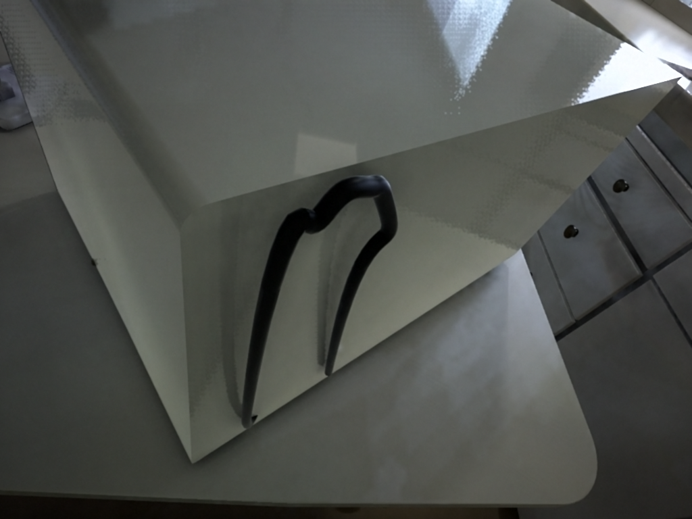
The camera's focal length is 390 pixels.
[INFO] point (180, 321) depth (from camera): 15.4 cm
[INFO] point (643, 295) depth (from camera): 82.1 cm
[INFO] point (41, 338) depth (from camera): 36.2 cm
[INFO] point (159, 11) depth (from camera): 17.2 cm
